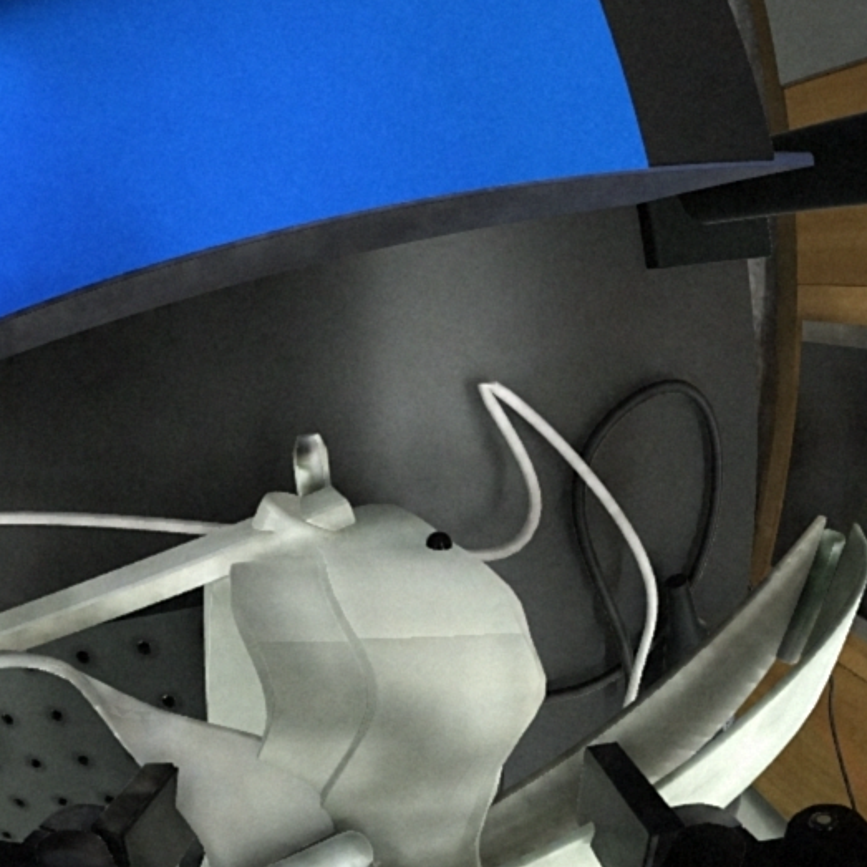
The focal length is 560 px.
Please check if the fingers are aligned to pixel [645, 468] within 2 inches.
Options: No | Yes
Answer: No
In this wrist-cam shot, is pixel [537, 461] on the left or the right side of the fingers?
Options: right | left
Answer: right
How far do the fingertips need to slide left or right to match up with pixel [115, 627]?
Options: left 3.8 inches | right 3.8 inches
Answer: left 3.8 inches
